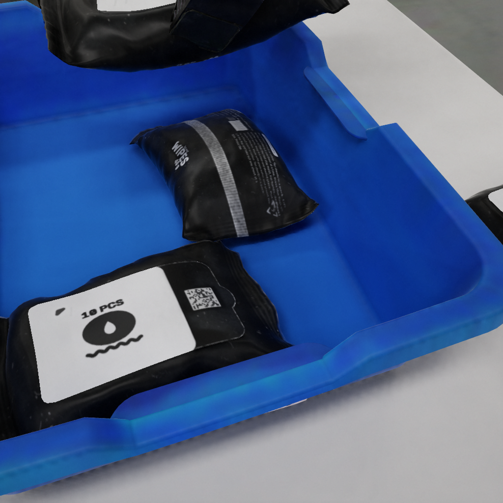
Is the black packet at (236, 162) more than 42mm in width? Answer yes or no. yes
